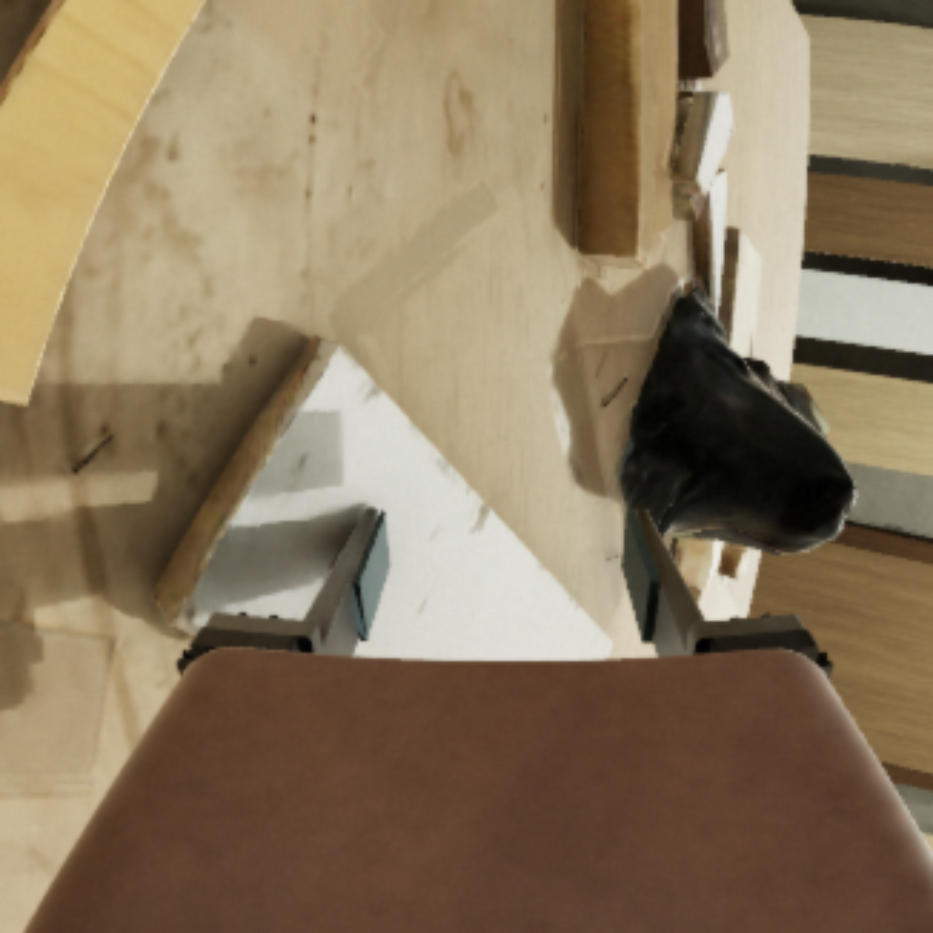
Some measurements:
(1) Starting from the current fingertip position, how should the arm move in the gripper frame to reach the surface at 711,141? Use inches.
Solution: right by 5.1; up by 5.8; forward by 9.4
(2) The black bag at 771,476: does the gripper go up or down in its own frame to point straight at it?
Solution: down
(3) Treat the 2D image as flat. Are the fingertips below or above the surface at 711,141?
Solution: below
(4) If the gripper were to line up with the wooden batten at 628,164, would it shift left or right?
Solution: right
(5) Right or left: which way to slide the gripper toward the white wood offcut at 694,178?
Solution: right
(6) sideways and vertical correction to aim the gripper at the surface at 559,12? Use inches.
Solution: right by 1.0; up by 7.9
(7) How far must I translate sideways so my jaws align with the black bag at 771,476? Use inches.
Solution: right by 6.4
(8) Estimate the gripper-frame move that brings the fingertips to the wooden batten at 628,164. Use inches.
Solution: right by 2.3; up by 4.9; forward by 5.5
